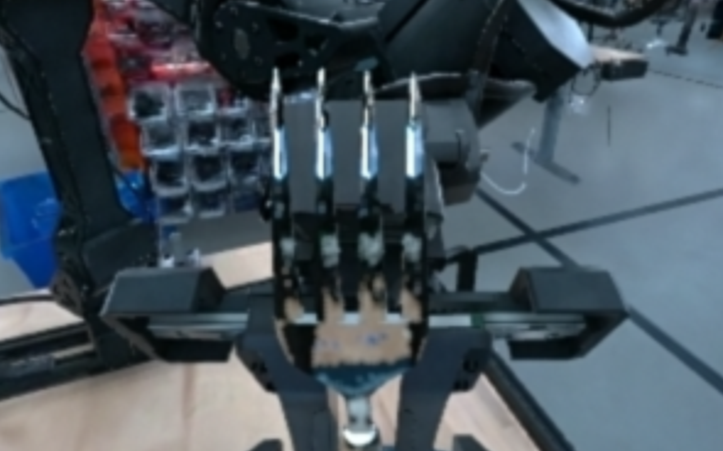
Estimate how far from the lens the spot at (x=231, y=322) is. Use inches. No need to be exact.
7 in
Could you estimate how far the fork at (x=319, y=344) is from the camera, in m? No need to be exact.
0.08 m
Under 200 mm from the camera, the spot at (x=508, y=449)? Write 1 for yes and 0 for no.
0
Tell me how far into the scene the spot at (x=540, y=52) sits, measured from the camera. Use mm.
145 mm
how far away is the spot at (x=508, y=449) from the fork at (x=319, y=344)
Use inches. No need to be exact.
16 in
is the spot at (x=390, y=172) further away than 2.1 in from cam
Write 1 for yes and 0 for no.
1
